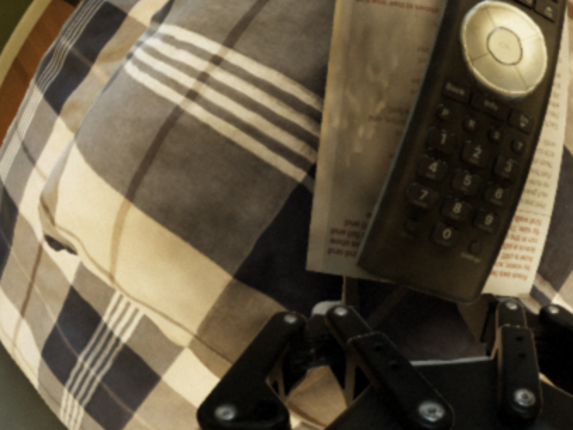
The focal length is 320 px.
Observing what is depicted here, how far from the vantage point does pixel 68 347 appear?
0.328 meters

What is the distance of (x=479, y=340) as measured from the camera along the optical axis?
0.113 meters

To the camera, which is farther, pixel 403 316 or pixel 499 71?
pixel 403 316

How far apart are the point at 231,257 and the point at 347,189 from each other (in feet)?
0.233

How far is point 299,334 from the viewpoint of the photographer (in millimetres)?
102

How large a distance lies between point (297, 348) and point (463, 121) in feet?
0.314

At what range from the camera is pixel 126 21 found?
30.3 cm

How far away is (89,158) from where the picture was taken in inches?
6.67

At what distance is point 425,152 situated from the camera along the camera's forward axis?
0.303 feet

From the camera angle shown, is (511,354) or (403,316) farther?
(403,316)

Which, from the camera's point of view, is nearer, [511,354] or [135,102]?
[511,354]

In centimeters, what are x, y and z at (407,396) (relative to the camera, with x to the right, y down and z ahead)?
(2.8, 4.3, 6.2)

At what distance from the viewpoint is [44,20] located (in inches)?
43.70

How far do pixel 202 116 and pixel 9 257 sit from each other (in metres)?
0.466

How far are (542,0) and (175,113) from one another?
0.556 ft

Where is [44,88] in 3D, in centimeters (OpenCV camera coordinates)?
(-34.4, -17.7, 33.0)

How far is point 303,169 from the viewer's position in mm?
151
